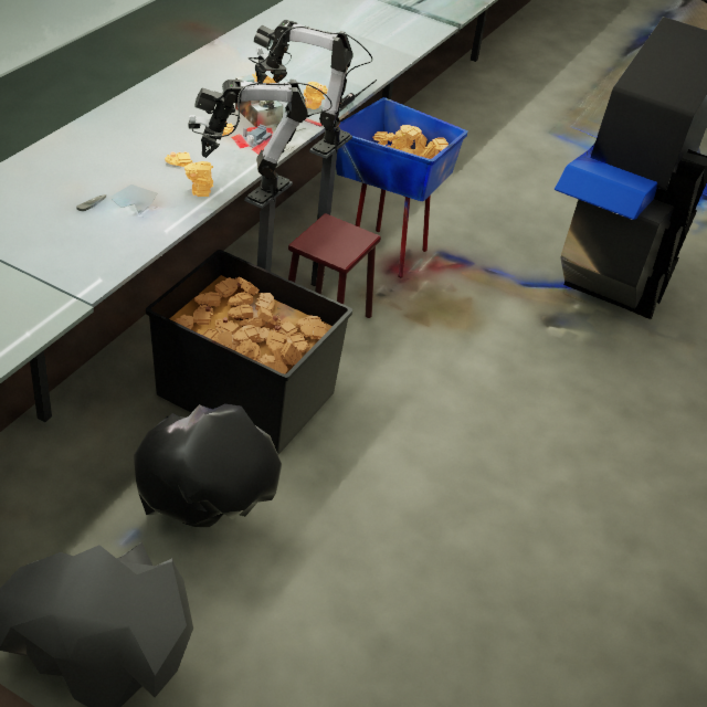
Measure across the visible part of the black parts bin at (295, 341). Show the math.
Actual size ≈ 80.3 cm
Edges: (152, 303), (334, 390)
Size in the image = √((334 − 152)² + (390 − 303)²) = 202 px
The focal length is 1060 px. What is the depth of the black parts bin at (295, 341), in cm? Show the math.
Distance from the camera = focal length × actual size ÷ size in the image = 1060 × 80.3 ÷ 202 = 421.4 cm
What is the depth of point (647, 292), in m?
4.828
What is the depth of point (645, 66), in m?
4.494
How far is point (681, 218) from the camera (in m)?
4.573
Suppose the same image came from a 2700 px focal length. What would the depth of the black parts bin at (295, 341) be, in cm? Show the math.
Distance from the camera = focal length × actual size ÷ size in the image = 2700 × 80.3 ÷ 202 = 1073.3 cm
